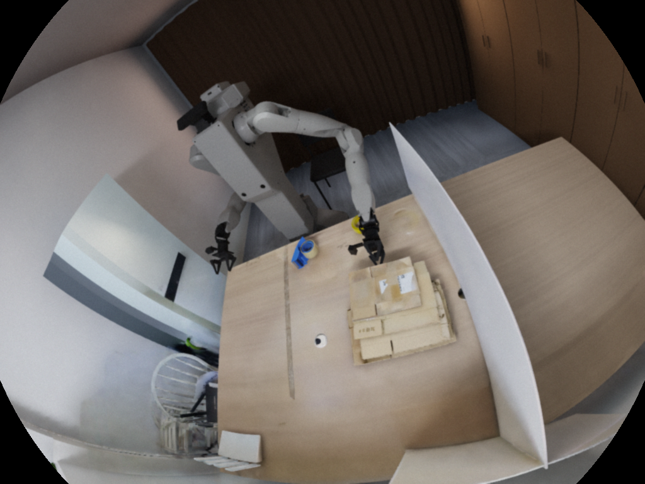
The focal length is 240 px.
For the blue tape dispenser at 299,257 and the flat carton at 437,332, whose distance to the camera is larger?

the blue tape dispenser

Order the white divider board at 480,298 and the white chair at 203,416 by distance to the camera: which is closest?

the white divider board

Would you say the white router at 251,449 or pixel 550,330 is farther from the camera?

the white router at 251,449

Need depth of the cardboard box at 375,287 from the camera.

approx. 87.4 centimeters

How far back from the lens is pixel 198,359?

approx. 123.0 centimeters

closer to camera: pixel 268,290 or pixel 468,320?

pixel 468,320

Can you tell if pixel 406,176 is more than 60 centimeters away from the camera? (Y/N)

Y

